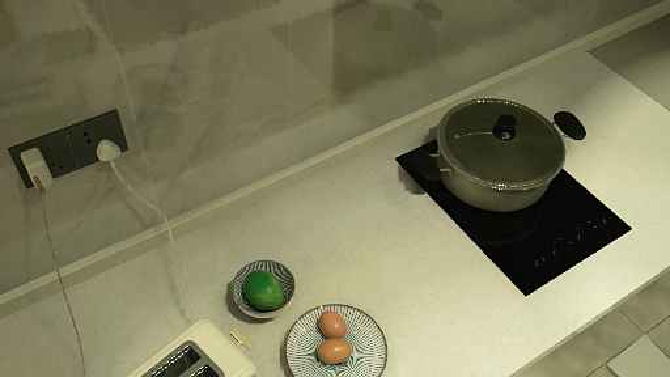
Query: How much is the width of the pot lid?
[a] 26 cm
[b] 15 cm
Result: a
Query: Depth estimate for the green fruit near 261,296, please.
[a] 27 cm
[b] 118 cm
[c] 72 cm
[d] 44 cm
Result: b
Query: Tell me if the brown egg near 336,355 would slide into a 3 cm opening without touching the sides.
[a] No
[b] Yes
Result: a
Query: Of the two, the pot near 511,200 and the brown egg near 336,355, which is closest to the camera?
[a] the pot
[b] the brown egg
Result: b
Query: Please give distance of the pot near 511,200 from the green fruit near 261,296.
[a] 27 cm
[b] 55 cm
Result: b
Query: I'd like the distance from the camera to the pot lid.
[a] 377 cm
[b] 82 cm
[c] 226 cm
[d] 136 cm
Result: d
